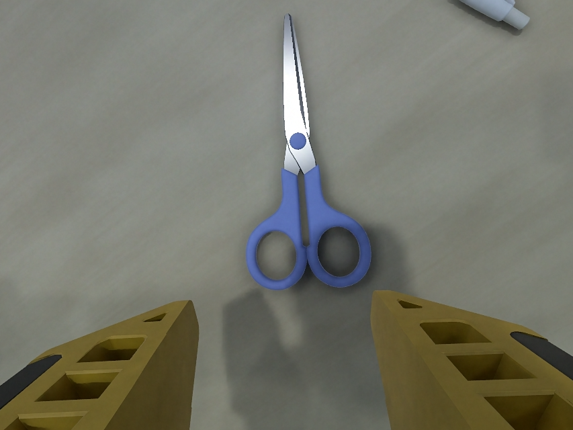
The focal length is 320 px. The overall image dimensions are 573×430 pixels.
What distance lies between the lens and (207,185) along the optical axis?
17.3 cm

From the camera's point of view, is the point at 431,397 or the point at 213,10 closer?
the point at 431,397

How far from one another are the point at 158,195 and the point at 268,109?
7.6 cm

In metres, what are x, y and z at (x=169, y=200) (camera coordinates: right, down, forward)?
(-0.065, -0.008, 0.175)

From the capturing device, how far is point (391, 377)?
0.08 meters

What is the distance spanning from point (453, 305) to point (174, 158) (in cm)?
16.8

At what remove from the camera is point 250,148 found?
6.67 inches

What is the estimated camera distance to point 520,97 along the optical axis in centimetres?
16.0

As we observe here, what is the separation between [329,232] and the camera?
0.17 m

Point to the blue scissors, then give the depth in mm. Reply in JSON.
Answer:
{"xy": [293, 134], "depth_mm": 161}

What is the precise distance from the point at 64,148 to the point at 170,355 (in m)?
0.16

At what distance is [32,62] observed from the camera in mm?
172

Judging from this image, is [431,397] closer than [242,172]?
Yes

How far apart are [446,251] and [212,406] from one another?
6.19 inches

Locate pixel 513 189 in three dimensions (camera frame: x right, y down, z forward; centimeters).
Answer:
(11.3, -1.3, 16.4)

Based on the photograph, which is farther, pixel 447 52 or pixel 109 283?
pixel 109 283

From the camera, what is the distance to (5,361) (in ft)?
0.62

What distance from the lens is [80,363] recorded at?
0.06 meters
